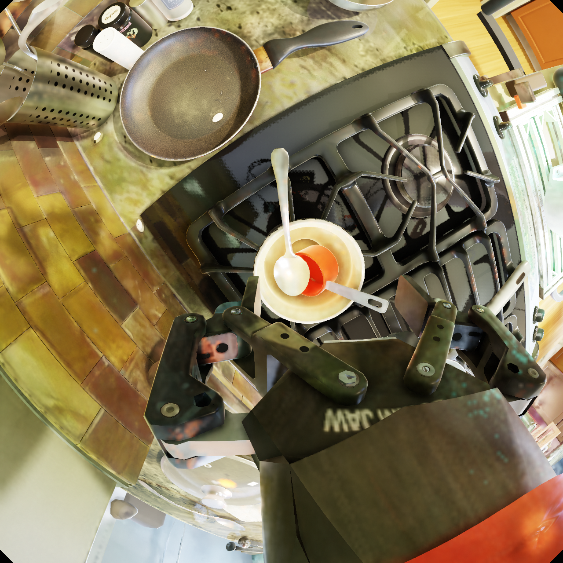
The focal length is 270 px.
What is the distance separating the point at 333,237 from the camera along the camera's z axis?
297 mm

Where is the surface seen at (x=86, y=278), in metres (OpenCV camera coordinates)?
(-0.228, -0.004, 0.256)

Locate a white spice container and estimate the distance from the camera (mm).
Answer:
(105, 45), 191 mm

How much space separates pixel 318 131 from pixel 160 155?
0.712ft

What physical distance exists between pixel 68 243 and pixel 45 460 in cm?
23.9

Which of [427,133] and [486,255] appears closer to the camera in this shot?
[427,133]

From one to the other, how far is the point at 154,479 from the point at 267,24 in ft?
2.605

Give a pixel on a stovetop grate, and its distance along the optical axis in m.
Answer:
(325, 150), 0.307 m

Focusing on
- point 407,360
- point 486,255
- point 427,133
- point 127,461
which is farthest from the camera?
point 486,255

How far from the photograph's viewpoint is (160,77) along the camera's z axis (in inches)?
11.15

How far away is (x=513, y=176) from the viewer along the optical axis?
0.339 metres

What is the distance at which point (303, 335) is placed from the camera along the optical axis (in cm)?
38.7

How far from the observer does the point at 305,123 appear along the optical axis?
0.318 meters

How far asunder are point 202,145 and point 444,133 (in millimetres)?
359

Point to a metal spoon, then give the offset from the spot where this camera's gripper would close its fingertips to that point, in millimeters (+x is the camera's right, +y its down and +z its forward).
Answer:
[286,267], offset (-24, -15, 127)

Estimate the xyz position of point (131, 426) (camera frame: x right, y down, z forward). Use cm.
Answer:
(-15.1, 14.7, 21.4)

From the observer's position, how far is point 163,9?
210 mm

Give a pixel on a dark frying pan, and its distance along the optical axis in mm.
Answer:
[186, 103], 302 mm

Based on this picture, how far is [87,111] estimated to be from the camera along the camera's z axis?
0.825ft

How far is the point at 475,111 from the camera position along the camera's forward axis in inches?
11.51

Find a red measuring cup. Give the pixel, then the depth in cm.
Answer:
(324, 267), 28.0 cm

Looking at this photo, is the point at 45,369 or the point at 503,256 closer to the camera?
the point at 45,369
